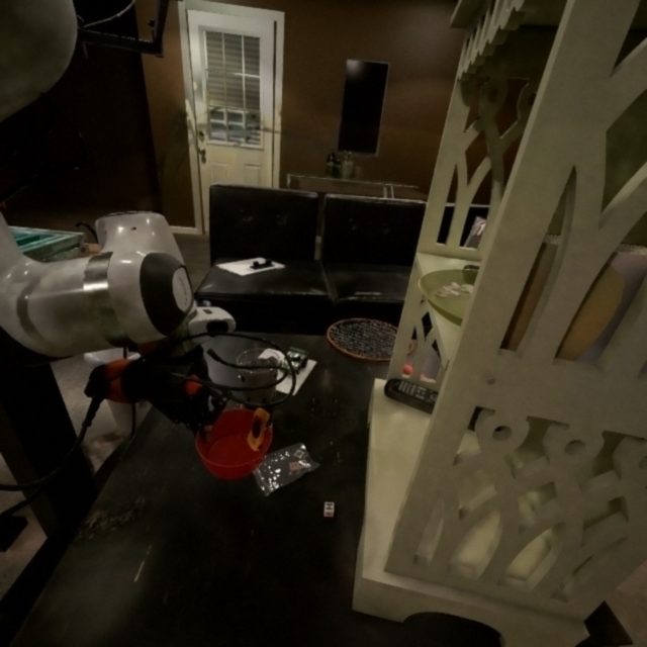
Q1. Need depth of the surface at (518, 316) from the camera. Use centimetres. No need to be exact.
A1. About 25cm.

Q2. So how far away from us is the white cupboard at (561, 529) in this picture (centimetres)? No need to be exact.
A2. About 33cm.

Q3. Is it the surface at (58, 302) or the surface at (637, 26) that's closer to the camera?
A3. The surface at (58, 302).

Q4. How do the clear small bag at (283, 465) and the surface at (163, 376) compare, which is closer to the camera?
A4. The surface at (163, 376).

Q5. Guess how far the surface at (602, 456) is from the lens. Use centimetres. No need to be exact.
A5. About 38cm.

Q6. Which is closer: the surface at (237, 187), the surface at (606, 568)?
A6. The surface at (606, 568).

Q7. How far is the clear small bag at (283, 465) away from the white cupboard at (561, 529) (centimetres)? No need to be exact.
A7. About 43cm.

